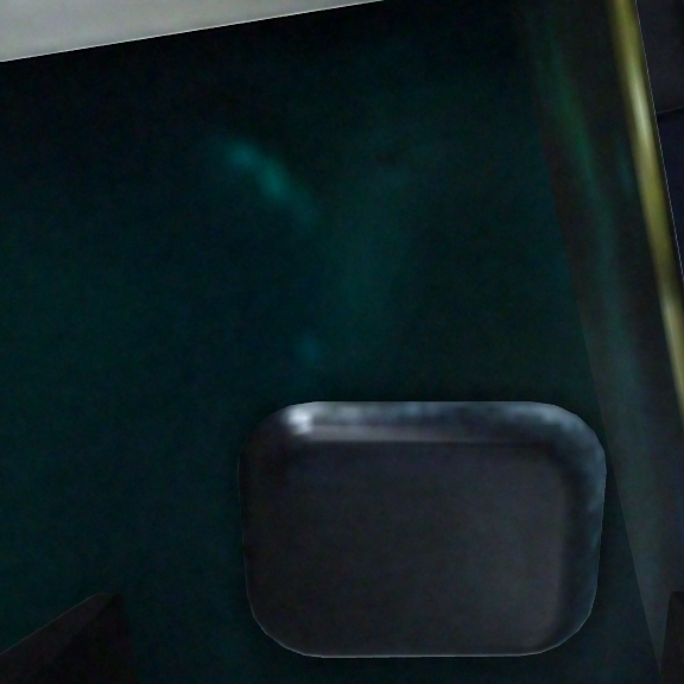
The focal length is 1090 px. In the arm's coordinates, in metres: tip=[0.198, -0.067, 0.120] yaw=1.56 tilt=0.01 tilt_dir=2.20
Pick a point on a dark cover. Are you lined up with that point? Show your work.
Dark cover: at (479, 572)
Spot straight below the gripper: (402, 527)
Offset right in the picture ≈ 0.010 m
Offset up in the picture ≈ -0.007 m
Picture right, in the arm's axes = (cos(yaw), sin(yaw)) = (cos(1.56), sin(1.56)) = (0.011, 1.000)
Picture up, in the arm's axes = (-sin(yaw), cos(yaw)) = (-1.000, 0.011)
Move = offset right * picture right + offset up * picture up = 0.010 * (0.011, 1.000) + (-0.007) * (-1.000, 0.011) = (0.007, 0.010) m
Goal = tip + move = (0.198, -0.067) + (0.007, 0.010) = (0.205, -0.057) m
Distance to move = sqrt(0.007^2 + 0.010^2) = 0.012 m
Lined up (within 0.02 m)? 0.012 < 0.02, so yes
